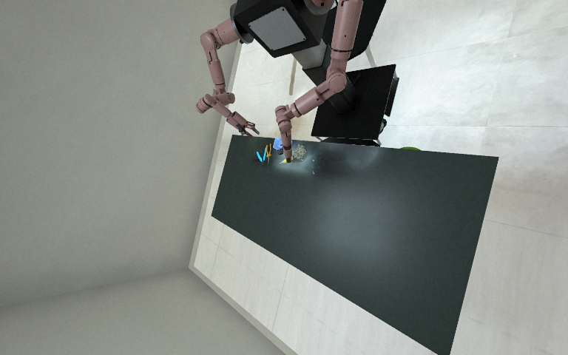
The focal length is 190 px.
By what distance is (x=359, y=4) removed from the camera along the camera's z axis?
55.2 cm

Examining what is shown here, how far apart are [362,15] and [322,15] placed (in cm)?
89.7

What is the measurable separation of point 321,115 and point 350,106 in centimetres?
30.7

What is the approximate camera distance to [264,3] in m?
0.731

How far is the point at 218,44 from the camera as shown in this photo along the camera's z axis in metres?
1.041

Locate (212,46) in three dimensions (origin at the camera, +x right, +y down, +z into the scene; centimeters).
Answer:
(-38.1, -70.0, 101.5)

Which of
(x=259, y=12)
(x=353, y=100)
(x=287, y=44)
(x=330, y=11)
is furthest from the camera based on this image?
(x=330, y=11)

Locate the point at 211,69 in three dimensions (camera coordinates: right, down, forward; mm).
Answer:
(-411, -617, 1084)

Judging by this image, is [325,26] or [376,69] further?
[325,26]

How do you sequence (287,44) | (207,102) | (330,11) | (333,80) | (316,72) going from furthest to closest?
1. (330,11)
2. (316,72)
3. (207,102)
4. (287,44)
5. (333,80)

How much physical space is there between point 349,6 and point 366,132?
0.975 meters

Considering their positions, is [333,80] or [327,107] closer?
[333,80]

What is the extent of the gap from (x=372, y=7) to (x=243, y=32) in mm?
1112

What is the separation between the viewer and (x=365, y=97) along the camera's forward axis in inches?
57.59

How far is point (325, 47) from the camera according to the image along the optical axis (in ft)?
3.460

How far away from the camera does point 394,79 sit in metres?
1.518

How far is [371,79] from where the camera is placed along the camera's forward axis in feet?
4.785

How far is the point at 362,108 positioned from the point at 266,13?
3.197 feet

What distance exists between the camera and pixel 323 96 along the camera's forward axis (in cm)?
72.0

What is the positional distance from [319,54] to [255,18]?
37.2 cm

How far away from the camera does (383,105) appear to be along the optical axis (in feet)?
4.508

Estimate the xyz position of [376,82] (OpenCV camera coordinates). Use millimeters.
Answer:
(694, -716, 1434)

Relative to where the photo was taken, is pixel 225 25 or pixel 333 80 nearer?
pixel 333 80
